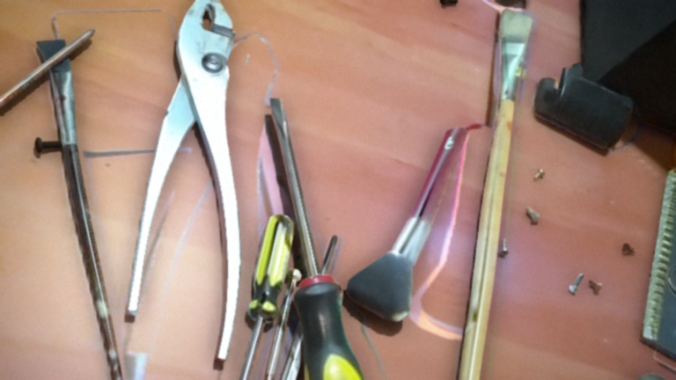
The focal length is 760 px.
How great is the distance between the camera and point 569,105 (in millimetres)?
475

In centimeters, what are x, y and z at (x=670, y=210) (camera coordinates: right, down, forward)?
(20.8, 1.3, 47.5)

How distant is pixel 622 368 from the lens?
0.415 metres

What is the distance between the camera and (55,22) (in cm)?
38.8

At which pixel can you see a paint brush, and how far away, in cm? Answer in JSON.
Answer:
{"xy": [516, 28], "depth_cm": 50.6}

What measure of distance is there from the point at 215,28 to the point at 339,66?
0.075 meters

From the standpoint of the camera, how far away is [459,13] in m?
0.503

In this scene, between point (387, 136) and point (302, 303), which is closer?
point (302, 303)

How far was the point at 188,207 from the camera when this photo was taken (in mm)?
366

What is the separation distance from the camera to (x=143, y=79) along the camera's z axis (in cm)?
39.1

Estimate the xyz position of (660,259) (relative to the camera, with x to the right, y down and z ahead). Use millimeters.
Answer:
(192, 42, 452)

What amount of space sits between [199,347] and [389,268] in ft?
0.326

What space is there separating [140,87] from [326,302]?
5.83 inches

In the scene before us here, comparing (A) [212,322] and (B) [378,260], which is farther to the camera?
(B) [378,260]

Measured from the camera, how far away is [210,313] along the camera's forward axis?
1.134 feet

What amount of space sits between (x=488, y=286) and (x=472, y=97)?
132mm

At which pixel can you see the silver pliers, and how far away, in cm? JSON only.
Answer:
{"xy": [197, 45], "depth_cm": 40.1}

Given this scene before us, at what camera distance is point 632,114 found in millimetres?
509

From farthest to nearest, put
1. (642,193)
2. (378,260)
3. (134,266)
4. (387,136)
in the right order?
1. (642,193)
2. (387,136)
3. (378,260)
4. (134,266)
